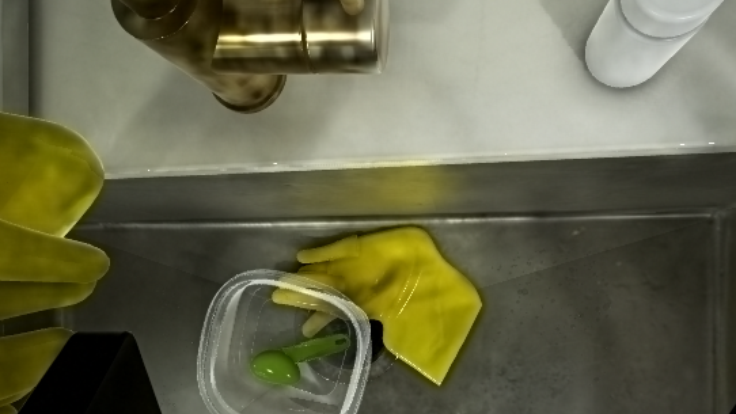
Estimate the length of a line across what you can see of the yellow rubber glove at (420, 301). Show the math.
Physical size ≈ 15.9 cm
Endpoints: (342, 239), (465, 337)
Apparent size = √((465 - 342)² + (337 - 239)²) = 157 px
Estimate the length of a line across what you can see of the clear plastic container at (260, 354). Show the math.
Physical size ≈ 17.0 cm
Endpoints: (201, 337), (366, 384)
Apparent size = √((366 - 201)² + (384 - 337)²) = 172 px
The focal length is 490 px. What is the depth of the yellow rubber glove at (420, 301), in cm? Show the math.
Distance from the camera = focal length · physical size / apparent size = 490 · 15.9 / 157 = 49.6 cm
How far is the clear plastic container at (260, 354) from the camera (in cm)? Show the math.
Distance from the camera = focal length · physical size / apparent size = 490 · 17.0 / 172 = 48.4 cm
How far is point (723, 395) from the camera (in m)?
0.44
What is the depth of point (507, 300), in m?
0.49
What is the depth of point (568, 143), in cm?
25.5
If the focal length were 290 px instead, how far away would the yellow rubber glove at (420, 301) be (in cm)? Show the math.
Distance from the camera = focal length · physical size / apparent size = 290 · 15.9 / 157 = 29.4 cm
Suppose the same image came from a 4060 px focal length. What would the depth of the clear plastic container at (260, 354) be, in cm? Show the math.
Distance from the camera = focal length · physical size / apparent size = 4060 · 17.0 / 172 = 401.3 cm
